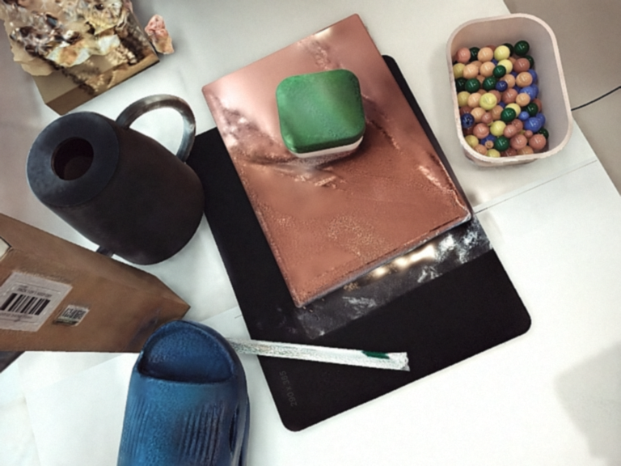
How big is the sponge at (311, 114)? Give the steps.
Actual size ≈ 9.3 cm
Opposite edges: (279, 119), (363, 107)
Apparent size = √((363 − 279)² + (119 − 107)²) = 85 px
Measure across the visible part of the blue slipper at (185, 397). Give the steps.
Actual size ≈ 11.3 cm
Opposite edges: (127, 389), (246, 406)
Apparent size = √((246 − 127)² + (406 − 389)²) = 120 px
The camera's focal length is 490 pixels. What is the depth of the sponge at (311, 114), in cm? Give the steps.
Distance from the camera = focal length × actual size ÷ apparent size = 490 × 9.3 ÷ 85 = 53.6 cm
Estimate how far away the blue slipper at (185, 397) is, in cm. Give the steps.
Distance from the camera = focal length × actual size ÷ apparent size = 490 × 11.3 ÷ 120 = 46.1 cm
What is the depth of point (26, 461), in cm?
53.8
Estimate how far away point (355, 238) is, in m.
0.547
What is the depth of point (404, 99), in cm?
57.8
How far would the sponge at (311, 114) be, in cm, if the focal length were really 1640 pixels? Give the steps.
Distance from the camera = focal length × actual size ÷ apparent size = 1640 × 9.3 ÷ 85 = 179.4 cm
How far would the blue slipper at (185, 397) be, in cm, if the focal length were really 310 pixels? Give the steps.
Distance from the camera = focal length × actual size ÷ apparent size = 310 × 11.3 ÷ 120 = 29.2 cm
